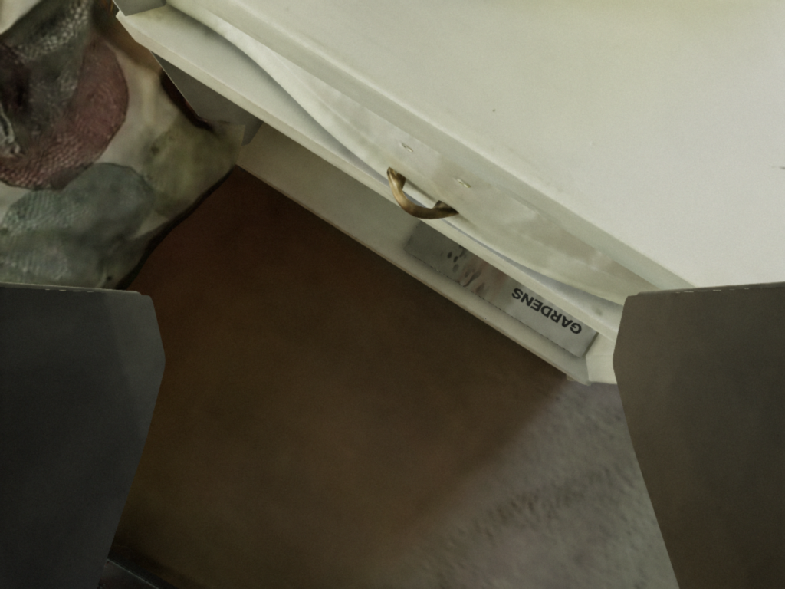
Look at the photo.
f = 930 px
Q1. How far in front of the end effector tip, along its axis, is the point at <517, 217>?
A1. 0.289 meters

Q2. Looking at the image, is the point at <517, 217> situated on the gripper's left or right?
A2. Right

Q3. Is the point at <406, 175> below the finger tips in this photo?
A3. No

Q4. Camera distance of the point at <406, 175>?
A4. 0.523 meters

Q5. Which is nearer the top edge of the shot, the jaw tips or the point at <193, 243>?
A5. The point at <193, 243>

